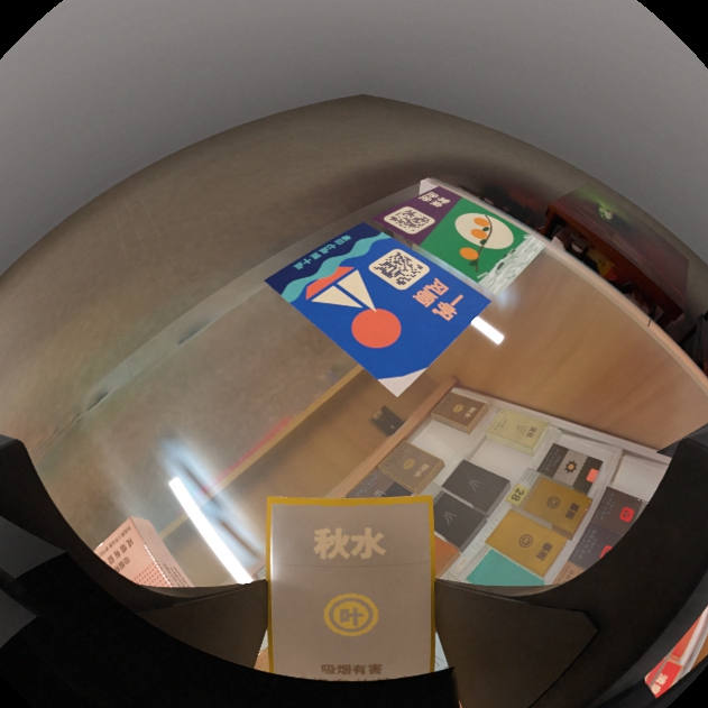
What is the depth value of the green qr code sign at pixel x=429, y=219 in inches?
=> 11.9
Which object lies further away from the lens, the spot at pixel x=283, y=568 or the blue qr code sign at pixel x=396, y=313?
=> blue qr code sign at pixel x=396, y=313
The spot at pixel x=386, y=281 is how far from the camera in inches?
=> 9.8
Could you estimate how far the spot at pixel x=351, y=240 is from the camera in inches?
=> 11.0
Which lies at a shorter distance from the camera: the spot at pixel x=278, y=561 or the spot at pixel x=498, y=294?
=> spot at pixel x=278, y=561
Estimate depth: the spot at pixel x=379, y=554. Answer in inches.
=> 4.0
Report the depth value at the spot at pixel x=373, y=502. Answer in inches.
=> 4.5
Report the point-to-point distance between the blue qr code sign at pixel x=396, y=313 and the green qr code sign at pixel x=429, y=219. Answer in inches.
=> 5.4
